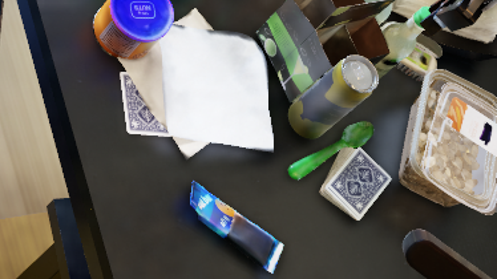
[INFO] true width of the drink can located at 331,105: 0.06 meters
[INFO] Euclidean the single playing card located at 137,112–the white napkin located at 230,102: 0.14 meters
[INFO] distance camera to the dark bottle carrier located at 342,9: 1.90 meters
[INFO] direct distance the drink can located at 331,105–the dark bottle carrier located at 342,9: 0.12 meters
